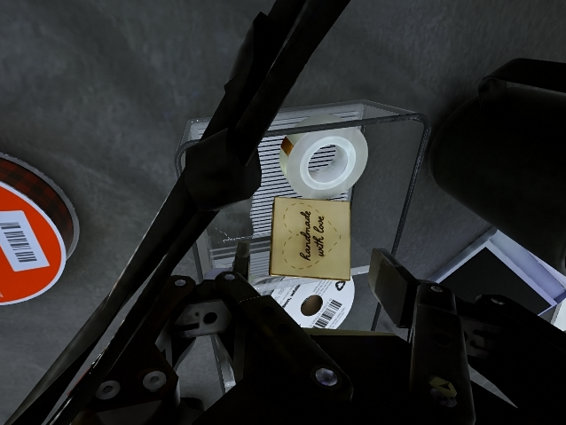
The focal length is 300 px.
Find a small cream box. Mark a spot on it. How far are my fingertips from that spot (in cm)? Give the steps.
Where the fingertips would meet: pixel (308, 256), depth ≈ 16.9 cm
Small cream box: pixel (305, 244), depth ≈ 19.4 cm
Ahead = object depth − fingertip depth = 19.4 − 16.9 = 2.5 cm
Right of the fingertips ≈ 0.4 cm
Down from the fingertips ≈ -0.4 cm
Straight-line distance = √(ahead² + right² + down²) = √(2.5² + 0.4² + (-0.4)²) = 2.6 cm
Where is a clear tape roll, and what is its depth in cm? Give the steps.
Position in the image: (317, 187)
Opposite edges: (281, 170), (367, 159)
Apparent span = √((367 − 281)² + (170 − 159)²) = 87 px
Real span ≈ 5.5 cm
Distance from the camera = focal length × real span ÷ apparent span = 300 × 5.5 ÷ 87 = 19.0 cm
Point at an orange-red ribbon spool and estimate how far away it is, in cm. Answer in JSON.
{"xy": [19, 231], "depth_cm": 17.2}
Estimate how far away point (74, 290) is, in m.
0.237
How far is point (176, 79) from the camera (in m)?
0.170
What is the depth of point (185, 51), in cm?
16.3
